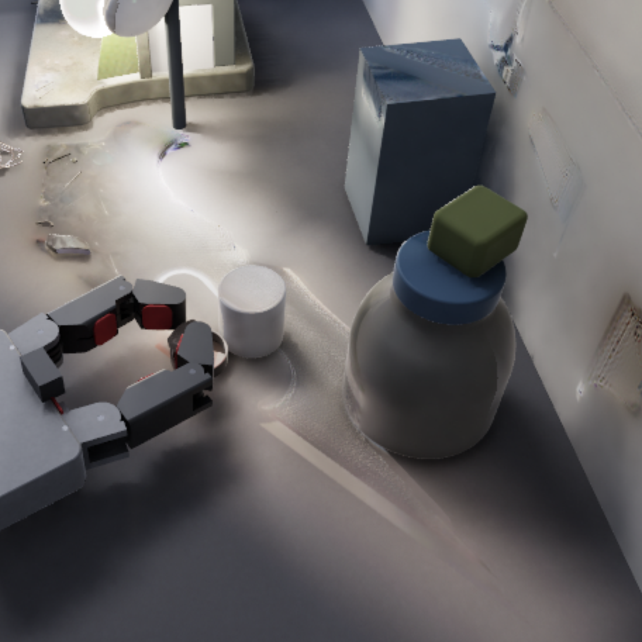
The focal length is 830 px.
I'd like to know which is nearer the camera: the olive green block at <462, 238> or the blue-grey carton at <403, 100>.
The olive green block.
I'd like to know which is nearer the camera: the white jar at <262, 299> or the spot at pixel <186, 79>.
The white jar at <262, 299>.
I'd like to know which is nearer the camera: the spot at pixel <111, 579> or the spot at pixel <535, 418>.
The spot at pixel <111, 579>.
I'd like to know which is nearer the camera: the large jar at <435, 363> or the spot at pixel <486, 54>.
The large jar at <435, 363>.
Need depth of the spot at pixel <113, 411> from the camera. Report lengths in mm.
704 millimeters.
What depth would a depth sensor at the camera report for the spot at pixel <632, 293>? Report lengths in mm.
696 millimeters.
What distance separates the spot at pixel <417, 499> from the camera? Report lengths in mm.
767 millimeters.
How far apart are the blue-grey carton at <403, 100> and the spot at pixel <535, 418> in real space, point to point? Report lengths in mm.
341 millimeters.
